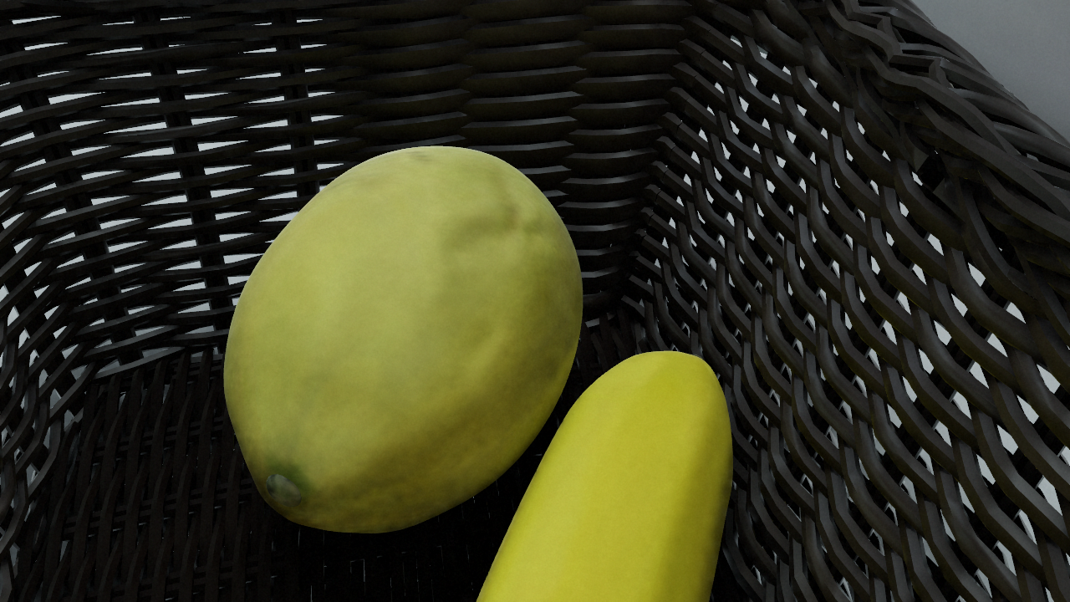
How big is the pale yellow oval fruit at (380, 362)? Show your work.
True size ≈ 7.3 cm
Endpoints: (256, 487), (546, 197)
Apparent size = √((546 − 256)² + (487 − 197)²) = 410 px
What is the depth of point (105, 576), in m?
0.201
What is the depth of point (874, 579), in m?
0.162
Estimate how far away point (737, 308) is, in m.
0.213
